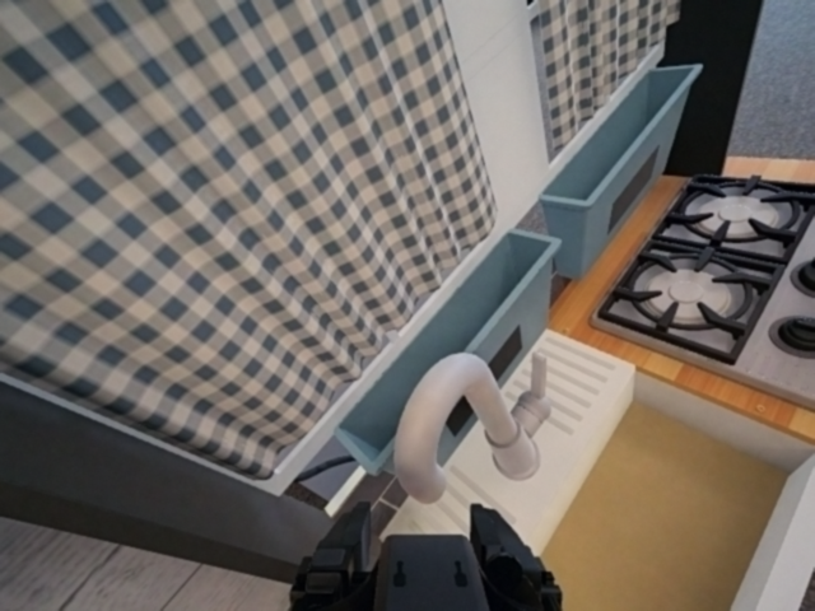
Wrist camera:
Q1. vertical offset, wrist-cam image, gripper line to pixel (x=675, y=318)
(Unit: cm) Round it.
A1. Up 9 cm.

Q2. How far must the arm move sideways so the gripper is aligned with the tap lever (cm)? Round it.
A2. Right 12 cm.

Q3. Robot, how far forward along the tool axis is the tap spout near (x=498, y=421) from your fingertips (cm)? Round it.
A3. 12 cm.

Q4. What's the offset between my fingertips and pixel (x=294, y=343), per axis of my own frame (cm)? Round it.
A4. Left 8 cm, up 8 cm, forward 5 cm.

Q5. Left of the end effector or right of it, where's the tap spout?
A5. Right.

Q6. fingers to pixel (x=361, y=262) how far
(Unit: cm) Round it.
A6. 15 cm.

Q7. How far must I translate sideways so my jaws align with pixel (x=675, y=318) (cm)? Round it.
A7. Right 29 cm.

